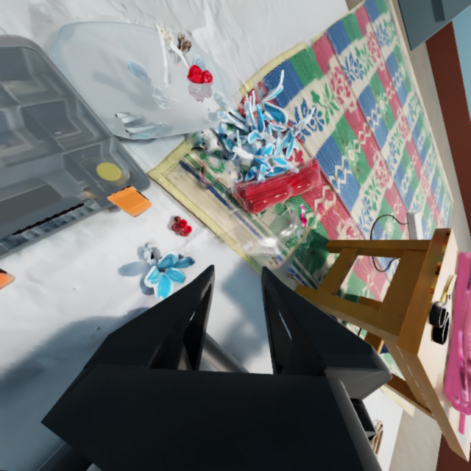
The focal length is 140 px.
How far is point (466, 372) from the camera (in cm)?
23.9
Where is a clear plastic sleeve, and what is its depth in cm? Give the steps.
Pixel: (273, 229)
Edge pixels: (267, 212), (270, 256)
Apparent span = √((270 - 267)² + (256 - 212)²) = 44 px
Actual span ≈ 12.5 cm
Distance = focal length · actual span / apparent span = 140 · 12.5 / 44 = 39.8 cm
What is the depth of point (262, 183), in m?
0.371
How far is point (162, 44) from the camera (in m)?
0.215
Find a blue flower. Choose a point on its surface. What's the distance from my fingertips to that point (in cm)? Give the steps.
Where the fingertips would meet: pixel (238, 272), depth ≈ 11.8 cm
Blue flower: pixel (163, 279), depth ≈ 27.2 cm
Ahead = object depth - fingertip depth = 27.2 - 11.8 = 15.4 cm
Right of the fingertips ≈ -14.3 cm
Down from the fingertips ≈ 5.5 cm
Straight-line distance = √(ahead² + right² + down²) = √(15.4² + (-14.3)² + 5.5²) = 21.7 cm
